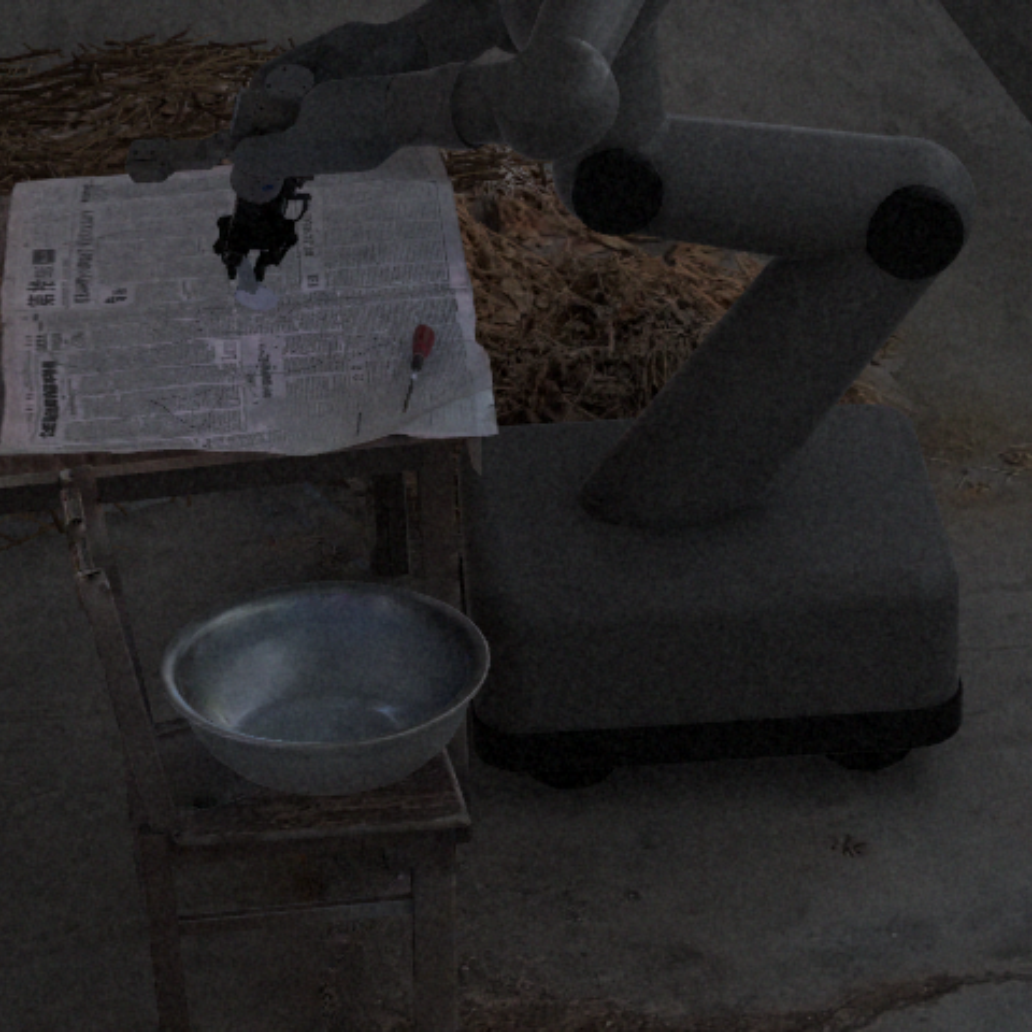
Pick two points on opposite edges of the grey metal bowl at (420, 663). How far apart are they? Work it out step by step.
True size ~ 34.0 cm
Opposite edges: (161, 688), (479, 688)
Apparent size = 479 - 161 = 318 px
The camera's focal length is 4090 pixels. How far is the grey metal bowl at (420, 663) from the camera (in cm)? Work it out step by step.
Distance from the camera = focal length * true size / apparent size = 4090 * 34.0 / 318 = 437.3 cm
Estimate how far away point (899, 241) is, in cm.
465.0
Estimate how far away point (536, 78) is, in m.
4.06
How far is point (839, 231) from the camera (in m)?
4.65
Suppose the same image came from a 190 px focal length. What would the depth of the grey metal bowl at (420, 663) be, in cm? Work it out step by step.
Distance from the camera = focal length * true size / apparent size = 190 * 34.0 / 318 = 20.3 cm
